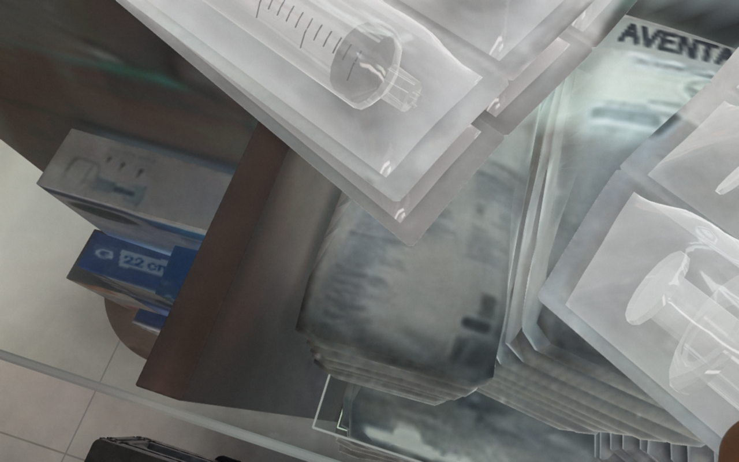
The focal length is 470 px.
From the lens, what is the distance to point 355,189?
14.6 centimetres

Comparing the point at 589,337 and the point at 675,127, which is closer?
the point at 589,337

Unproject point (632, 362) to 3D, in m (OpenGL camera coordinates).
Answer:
(0.071, -0.035, -0.126)

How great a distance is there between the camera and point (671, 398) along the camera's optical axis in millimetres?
123

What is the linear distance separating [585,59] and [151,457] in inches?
25.05

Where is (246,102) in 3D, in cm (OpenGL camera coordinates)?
(-4.1, 4.3, -15.9)

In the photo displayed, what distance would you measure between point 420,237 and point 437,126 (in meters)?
0.033

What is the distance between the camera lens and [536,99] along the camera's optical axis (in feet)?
0.524

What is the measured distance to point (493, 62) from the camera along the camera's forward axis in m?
0.136

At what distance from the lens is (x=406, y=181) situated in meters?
0.121

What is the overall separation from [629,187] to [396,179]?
0.078 meters

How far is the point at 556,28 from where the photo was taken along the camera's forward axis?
0.463 ft

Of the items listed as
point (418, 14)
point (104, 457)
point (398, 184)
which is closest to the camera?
point (398, 184)

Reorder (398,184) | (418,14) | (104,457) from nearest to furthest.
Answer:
(398,184) → (418,14) → (104,457)

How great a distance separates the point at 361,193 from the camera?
0.479 feet

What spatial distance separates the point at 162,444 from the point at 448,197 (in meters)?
0.712

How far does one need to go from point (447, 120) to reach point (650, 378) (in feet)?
0.286

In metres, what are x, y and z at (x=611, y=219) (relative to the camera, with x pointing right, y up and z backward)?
(0.073, 0.003, -0.142)

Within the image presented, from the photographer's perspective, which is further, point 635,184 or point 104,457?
point 104,457

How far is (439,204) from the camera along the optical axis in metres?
0.144

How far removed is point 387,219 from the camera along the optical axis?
0.467ft

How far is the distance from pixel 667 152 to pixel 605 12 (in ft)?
0.201
